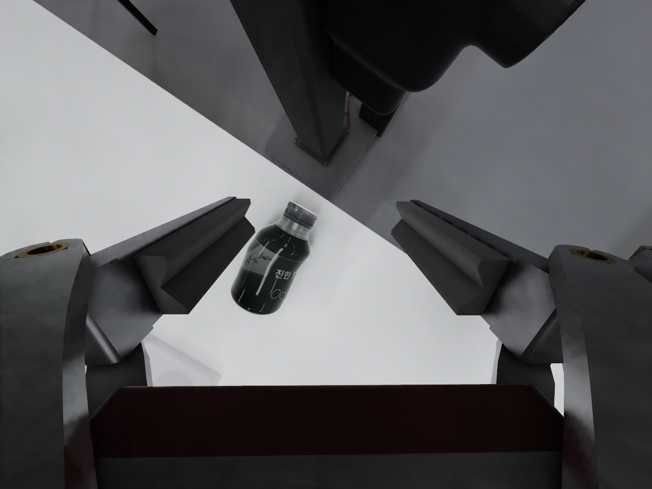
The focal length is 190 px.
Operator: the point at x=287, y=41 further than 60 centimetres from cam
Robot: No
Operator: distance camera the point at x=281, y=268
Robot: 20.6 centimetres from the camera.
Operator: So how far is the black bottle located at x=267, y=289 from the point at x=416, y=190?
Robot: roughly 101.0 centimetres
